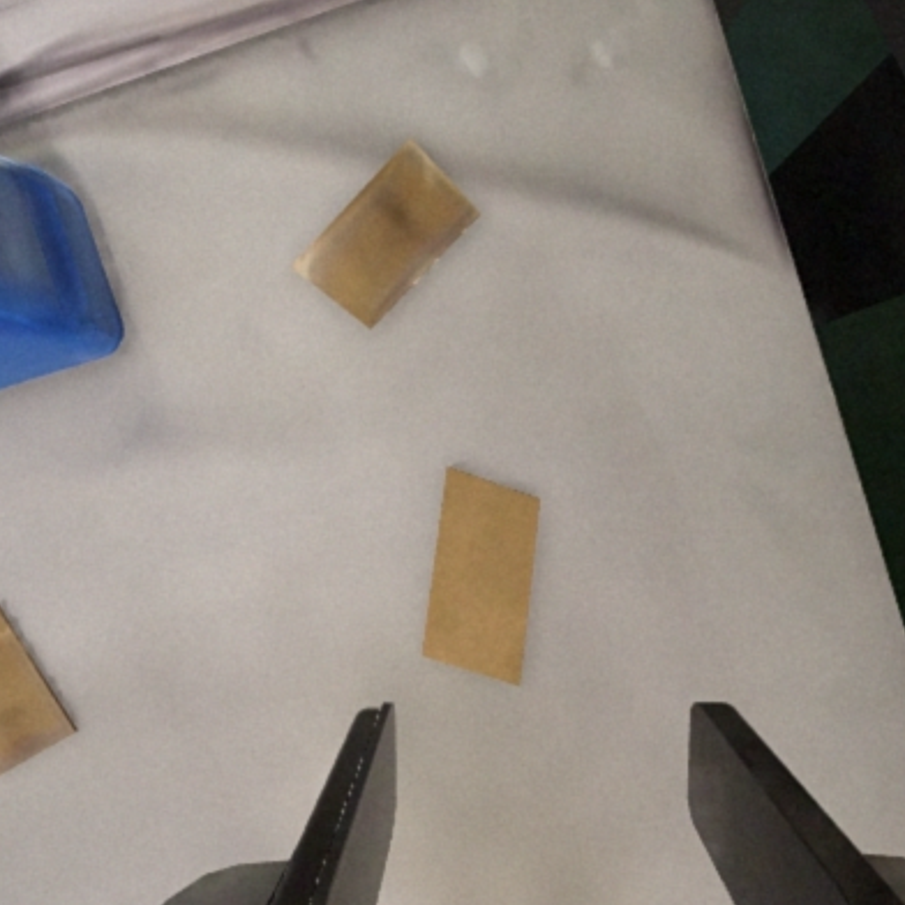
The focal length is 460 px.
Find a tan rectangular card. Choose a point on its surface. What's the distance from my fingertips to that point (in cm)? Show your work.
Where the fingertips would meet: pixel (540, 748), depth ≈ 8.3 cm
Tan rectangular card: pixel (488, 536), depth ≈ 18.2 cm
Forward = object depth − fingertip depth = 18.2 − 8.3 = 9.9 cm
Right of the fingertips ≈ -0.8 cm
Down from the fingertips ≈ -2.1 cm
Total distance = √(forward² + right² + down²) = √(9.9² + (-0.8)² + (-2.1)²) = 10.2 cm
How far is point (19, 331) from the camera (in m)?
0.158
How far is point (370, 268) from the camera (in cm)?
17.9
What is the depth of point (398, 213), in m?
0.178
